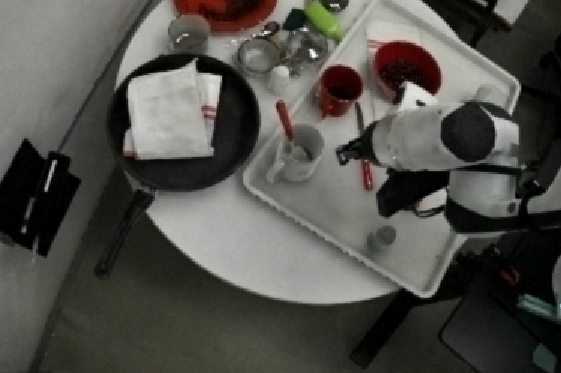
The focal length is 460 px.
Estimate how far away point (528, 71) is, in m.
2.131
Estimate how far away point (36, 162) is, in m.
0.944
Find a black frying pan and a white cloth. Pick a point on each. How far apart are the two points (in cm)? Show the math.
Black frying pan: pixel (183, 177), depth ~ 89.2 cm
White cloth: pixel (185, 104), depth ~ 85.9 cm
Offset in the image plane ~ 14.2 cm
Depth offset = 89.2 - 85.9 = 3.3 cm
Distance = sqrt(offset in the image plane**2 + depth offset**2) = sqrt(14.2**2 + 3.3**2) = 14.6 cm
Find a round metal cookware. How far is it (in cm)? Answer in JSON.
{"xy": [332, 2], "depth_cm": 108.8}
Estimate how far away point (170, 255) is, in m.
1.537
